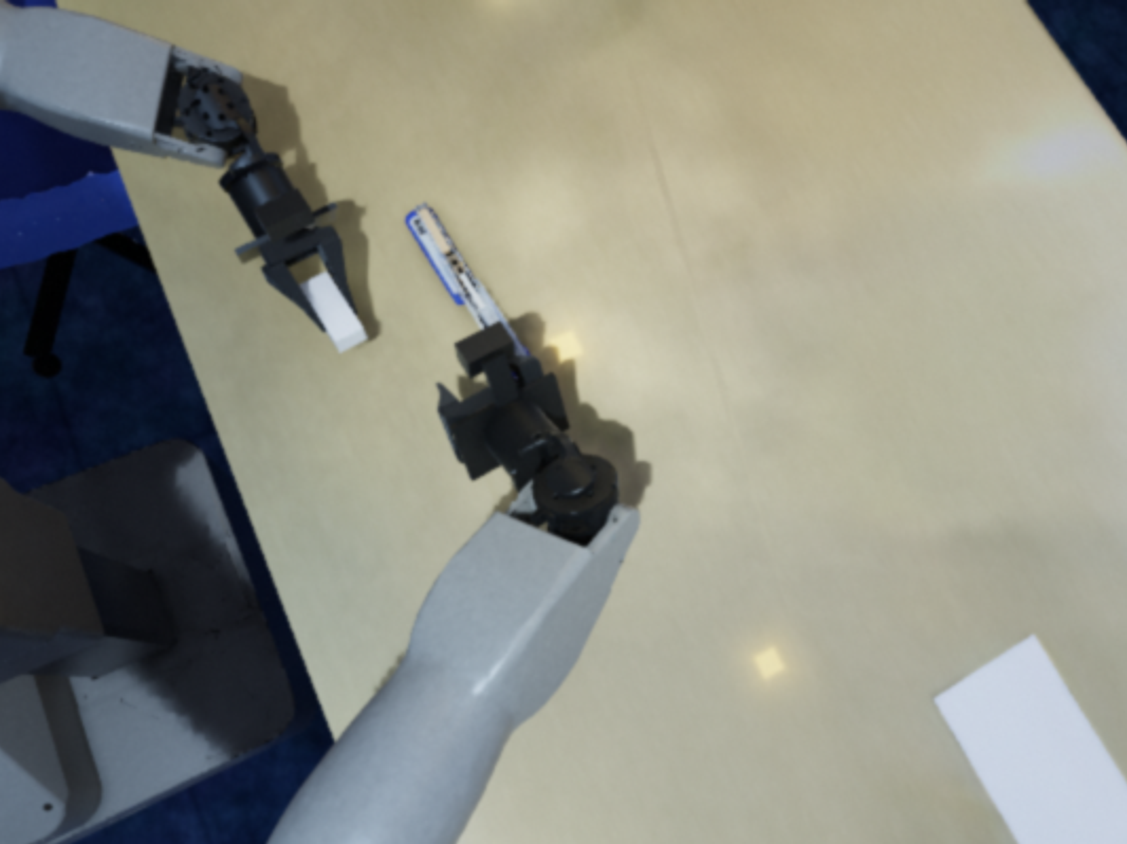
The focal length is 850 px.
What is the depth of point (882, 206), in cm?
106.0
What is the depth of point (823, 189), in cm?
105.5
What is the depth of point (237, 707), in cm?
124.7
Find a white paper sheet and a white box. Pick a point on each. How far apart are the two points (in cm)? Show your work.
White paper sheet: pixel (1026, 724), depth ≈ 88.4 cm
White box: pixel (324, 299), depth ≈ 83.7 cm
Offset in the image plane ≈ 84.0 cm
Depth offset = 88.4 − 83.7 = 4.7 cm
Distance = √(offset in the image plane² + depth offset²) = √(84.0² + 4.7²) = 84.1 cm
